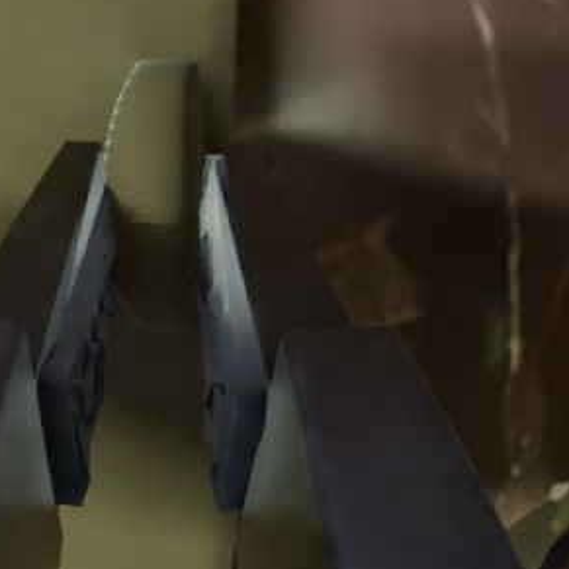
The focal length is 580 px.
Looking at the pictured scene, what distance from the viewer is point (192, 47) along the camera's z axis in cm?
6.8

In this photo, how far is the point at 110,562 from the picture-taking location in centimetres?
12.9

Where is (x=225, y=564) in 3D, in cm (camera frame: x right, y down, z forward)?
(-1.1, 6.7, 12.7)

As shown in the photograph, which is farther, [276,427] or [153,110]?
[153,110]

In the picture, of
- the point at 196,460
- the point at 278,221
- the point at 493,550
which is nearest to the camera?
the point at 493,550

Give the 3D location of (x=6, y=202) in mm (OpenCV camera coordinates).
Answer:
(-45, -12, 85)

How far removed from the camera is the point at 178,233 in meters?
0.060

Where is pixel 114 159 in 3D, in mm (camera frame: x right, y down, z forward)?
(-18, -13, 57)

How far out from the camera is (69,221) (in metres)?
0.049

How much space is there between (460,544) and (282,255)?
1.21 inches

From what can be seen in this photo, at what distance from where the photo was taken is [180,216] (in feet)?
0.196

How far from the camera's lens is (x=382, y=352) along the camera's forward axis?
33mm

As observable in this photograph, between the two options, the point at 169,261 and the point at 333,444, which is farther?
the point at 169,261

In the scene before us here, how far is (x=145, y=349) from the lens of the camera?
0.290 feet

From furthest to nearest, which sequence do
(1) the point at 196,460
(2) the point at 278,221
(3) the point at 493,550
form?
(1) the point at 196,460
(2) the point at 278,221
(3) the point at 493,550

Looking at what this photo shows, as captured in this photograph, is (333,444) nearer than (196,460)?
Yes

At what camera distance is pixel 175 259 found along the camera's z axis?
0.061m

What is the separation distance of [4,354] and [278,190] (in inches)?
1.46

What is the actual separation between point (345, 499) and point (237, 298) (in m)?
0.022

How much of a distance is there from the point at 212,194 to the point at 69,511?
3.99 inches

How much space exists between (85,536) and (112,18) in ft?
0.383

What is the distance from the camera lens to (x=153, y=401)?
10.4 centimetres

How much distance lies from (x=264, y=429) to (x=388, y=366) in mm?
10
